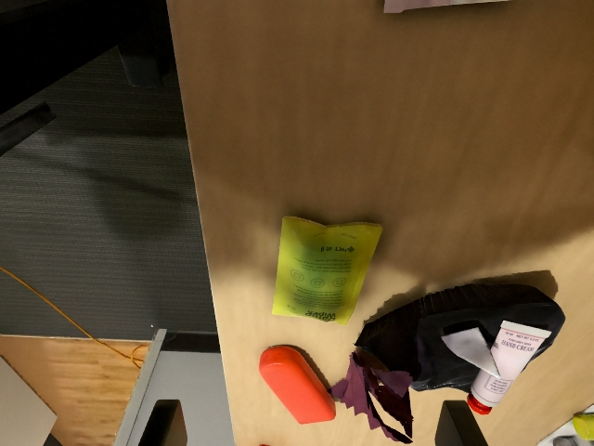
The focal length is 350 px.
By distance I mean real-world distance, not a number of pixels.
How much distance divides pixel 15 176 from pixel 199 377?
98.4 centimetres

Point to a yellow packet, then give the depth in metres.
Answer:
[321,290], 0.234 metres

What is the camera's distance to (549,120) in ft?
0.584

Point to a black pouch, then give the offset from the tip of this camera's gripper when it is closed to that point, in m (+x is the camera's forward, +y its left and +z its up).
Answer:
(460, 347), offset (0.100, -0.103, -0.020)

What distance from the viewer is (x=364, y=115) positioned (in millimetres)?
179

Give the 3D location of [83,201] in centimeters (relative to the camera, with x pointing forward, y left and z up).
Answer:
(116.6, 70.6, 7.2)

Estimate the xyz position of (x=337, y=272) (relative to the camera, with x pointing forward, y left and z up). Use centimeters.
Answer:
(22.5, -2.6, -3.2)

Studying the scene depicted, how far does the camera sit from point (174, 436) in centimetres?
10.9

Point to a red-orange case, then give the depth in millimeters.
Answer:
(293, 378), 308 millimeters

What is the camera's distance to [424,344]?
0.239m

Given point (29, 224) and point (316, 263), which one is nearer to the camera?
point (316, 263)

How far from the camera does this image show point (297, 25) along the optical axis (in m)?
0.154

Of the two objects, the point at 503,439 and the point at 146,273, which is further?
the point at 146,273

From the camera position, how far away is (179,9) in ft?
0.495

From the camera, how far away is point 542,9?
5.83 inches

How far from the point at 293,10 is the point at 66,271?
5.113ft

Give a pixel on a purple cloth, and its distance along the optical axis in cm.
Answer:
[361, 402], 29.5 cm

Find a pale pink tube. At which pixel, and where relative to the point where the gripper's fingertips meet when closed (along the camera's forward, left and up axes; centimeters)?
(504, 347), offset (9.9, -13.1, -2.0)

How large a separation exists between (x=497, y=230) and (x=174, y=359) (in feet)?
5.095

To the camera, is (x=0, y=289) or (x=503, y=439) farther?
(x=0, y=289)

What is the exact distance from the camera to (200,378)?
1448 millimetres

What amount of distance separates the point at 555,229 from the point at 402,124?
129 mm
